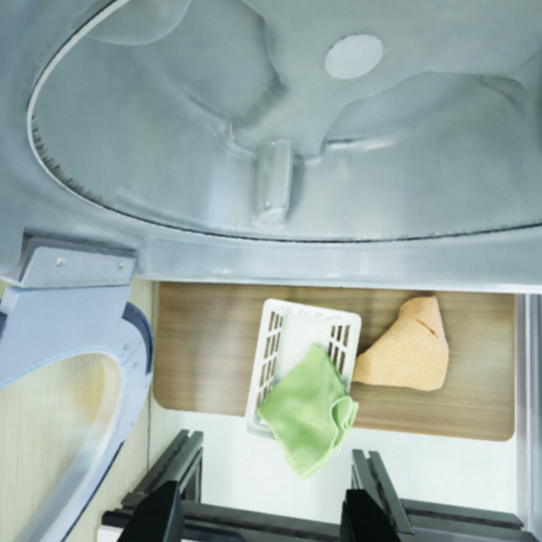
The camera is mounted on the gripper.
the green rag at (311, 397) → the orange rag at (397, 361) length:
10 centimeters
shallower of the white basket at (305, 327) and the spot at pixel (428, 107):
The spot at pixel (428, 107)
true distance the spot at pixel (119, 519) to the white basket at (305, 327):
27 centimeters
